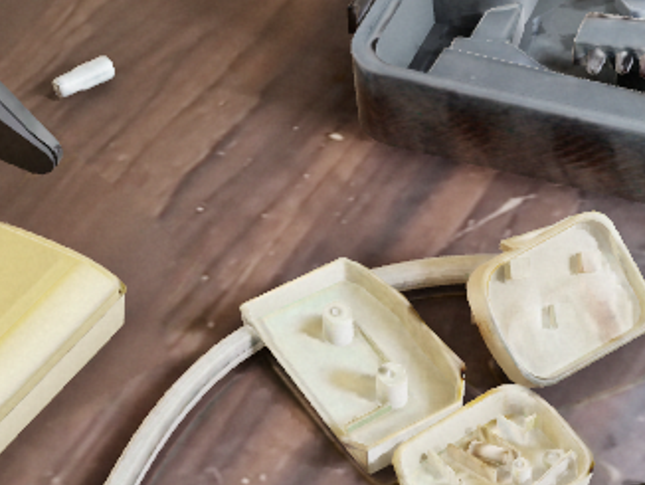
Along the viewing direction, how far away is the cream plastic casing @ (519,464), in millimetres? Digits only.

732

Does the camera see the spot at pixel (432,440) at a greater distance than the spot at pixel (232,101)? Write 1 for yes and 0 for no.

0

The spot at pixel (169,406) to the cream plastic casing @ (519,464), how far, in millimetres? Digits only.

100

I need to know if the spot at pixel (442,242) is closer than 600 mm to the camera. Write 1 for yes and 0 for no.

0

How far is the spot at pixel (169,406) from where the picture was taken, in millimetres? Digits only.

752

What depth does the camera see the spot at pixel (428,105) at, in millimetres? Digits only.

824

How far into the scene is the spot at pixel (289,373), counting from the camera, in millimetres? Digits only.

761

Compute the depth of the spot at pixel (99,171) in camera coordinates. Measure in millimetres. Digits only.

841

